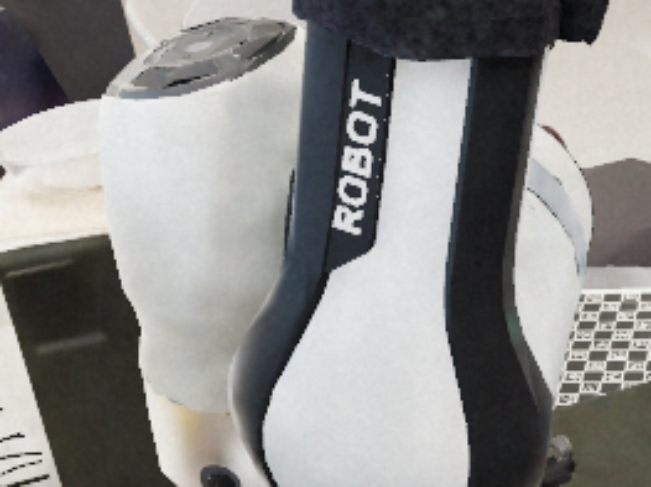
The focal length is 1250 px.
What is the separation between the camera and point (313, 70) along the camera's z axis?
32.2 cm

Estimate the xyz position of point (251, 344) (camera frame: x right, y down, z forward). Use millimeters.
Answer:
(-22, 30, 365)

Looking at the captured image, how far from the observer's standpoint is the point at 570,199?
43.6 cm

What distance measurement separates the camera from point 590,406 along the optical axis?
74.0 centimetres

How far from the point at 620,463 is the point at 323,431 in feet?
1.244

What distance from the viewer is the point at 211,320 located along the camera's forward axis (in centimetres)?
45.1

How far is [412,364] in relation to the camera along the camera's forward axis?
338 millimetres

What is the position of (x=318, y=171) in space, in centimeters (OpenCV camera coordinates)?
(-0.2, -1.8, 32.9)

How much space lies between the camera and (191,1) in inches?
43.15

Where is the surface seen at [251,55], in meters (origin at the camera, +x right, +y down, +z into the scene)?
(-0.024, -0.062, 0.424)

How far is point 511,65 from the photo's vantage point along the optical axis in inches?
12.06

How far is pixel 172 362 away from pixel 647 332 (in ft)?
2.923

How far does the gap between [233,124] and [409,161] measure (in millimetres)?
114

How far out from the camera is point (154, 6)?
1.030 metres

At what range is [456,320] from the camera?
13.06 inches
